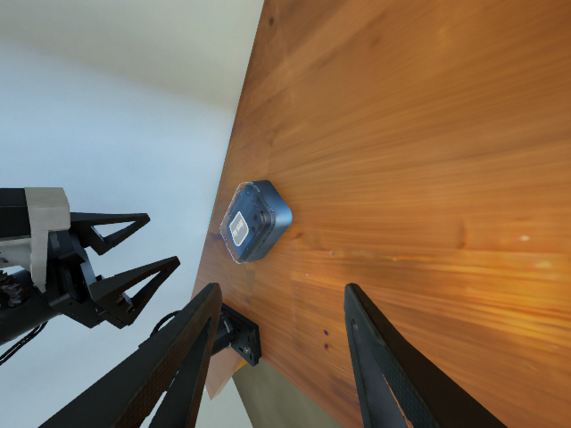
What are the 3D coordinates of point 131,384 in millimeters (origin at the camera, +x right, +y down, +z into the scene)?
(-38, 43, 48)

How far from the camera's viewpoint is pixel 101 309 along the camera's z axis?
18.3cm

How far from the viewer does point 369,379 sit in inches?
3.03

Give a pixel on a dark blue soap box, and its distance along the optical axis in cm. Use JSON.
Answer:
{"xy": [244, 219], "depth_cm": 27.8}

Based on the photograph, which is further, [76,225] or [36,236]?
[76,225]

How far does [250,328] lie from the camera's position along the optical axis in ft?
1.182

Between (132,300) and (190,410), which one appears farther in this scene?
(132,300)

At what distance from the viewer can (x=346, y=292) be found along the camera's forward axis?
0.096m

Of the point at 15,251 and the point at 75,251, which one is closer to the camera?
the point at 15,251

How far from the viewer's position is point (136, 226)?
280 millimetres

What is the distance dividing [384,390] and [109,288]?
0.228m

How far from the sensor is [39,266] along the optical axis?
167mm

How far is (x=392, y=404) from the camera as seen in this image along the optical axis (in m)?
0.073

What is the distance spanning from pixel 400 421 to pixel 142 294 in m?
0.257

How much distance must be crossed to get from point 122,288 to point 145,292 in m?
0.040

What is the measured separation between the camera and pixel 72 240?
0.212m

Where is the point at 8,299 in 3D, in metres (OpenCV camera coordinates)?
(-0.233, 0.072, 0.163)
